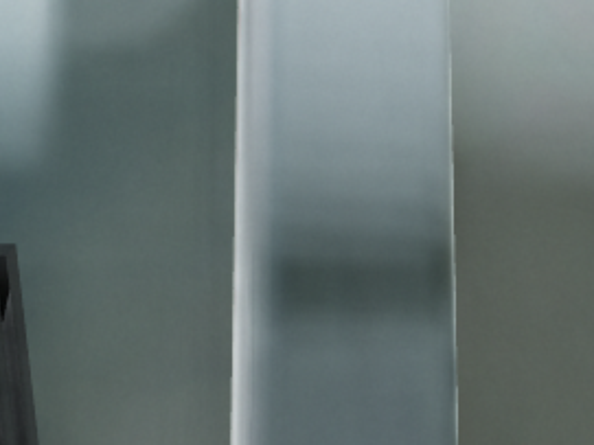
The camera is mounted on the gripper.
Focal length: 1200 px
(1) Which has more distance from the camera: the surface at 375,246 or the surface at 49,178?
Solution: the surface at 49,178
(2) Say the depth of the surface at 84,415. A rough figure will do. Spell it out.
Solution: fourteen centimetres
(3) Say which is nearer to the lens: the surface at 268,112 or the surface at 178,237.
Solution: the surface at 268,112
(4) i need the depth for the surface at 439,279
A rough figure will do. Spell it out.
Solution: six centimetres
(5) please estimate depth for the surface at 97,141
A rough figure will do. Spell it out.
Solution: fifteen centimetres
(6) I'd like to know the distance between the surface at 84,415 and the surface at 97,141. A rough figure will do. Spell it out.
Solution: three centimetres
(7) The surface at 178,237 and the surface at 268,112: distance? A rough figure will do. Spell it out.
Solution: eight centimetres
